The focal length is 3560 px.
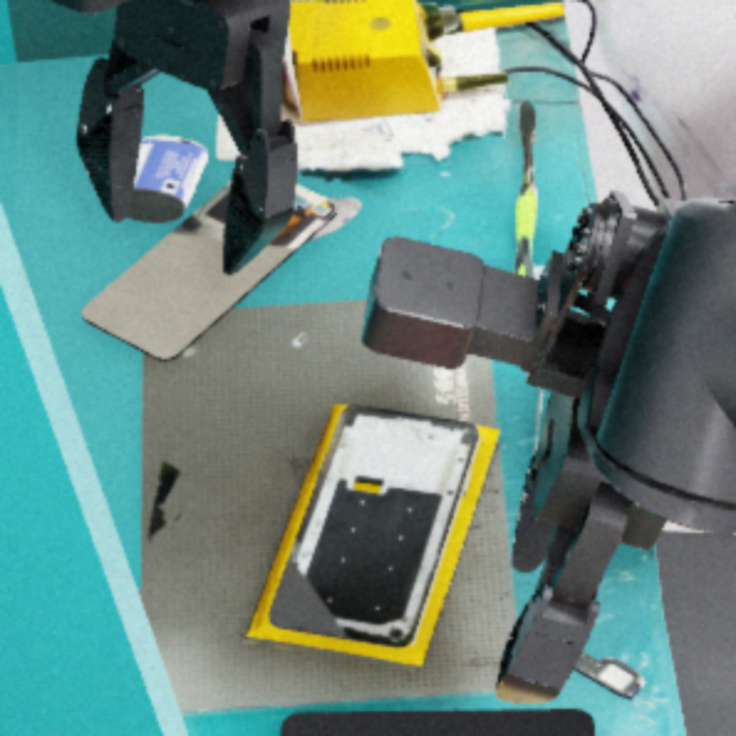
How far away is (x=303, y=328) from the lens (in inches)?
79.31

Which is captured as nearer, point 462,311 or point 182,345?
point 462,311

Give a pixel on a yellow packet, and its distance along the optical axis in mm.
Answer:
(432, 603), 1857 mm

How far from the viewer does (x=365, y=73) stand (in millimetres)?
2104

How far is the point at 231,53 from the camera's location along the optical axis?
1.924 metres

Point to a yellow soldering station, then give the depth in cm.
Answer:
(355, 73), 210.3 cm

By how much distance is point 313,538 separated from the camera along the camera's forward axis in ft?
6.181

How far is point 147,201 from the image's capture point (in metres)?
2.074

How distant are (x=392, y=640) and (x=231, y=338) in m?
0.255

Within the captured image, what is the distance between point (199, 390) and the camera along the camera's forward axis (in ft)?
6.509

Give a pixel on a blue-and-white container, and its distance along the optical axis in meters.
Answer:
(162, 164), 2.090 meters

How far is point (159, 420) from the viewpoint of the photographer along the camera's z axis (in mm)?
1969

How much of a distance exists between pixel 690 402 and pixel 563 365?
0.525ft

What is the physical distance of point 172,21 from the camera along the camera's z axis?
1938 mm

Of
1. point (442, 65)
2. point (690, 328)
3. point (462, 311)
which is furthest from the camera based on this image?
point (442, 65)

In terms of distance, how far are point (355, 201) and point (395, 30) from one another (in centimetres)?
10.8

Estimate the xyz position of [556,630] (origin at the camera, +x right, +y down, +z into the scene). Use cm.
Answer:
(8.4, 11.7, 158.6)

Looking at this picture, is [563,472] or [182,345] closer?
[563,472]

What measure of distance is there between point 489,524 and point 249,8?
1.010 feet

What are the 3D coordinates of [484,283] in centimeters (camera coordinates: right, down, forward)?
(5.0, -3.6, 154.2)
